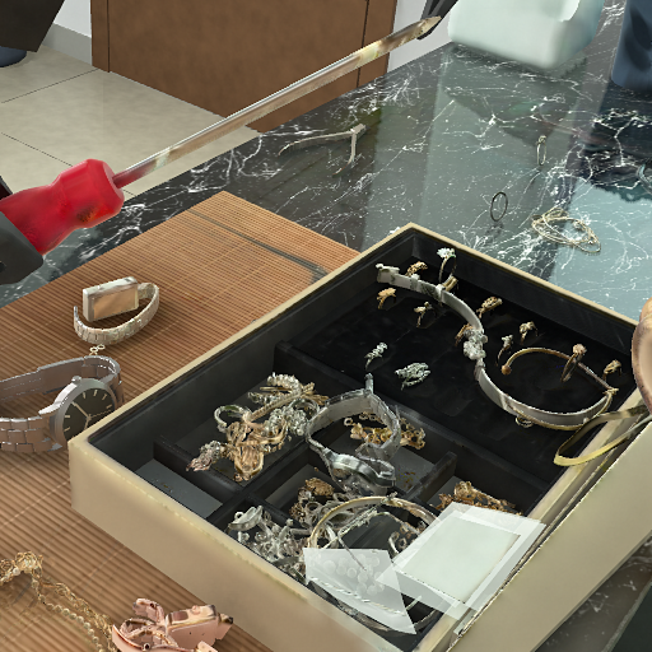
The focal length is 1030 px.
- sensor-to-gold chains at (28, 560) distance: 16.4 inches.
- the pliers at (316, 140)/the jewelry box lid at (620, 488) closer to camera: The jewelry box lid.
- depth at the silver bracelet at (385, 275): 23.2 inches.
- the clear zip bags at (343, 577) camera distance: 15.5 inches.
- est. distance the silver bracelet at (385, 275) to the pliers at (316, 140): 9.3 inches.
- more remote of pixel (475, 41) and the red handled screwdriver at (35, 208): Pixel (475, 41).
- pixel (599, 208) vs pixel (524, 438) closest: Pixel (524, 438).
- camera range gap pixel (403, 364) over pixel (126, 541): 3.5 inches.
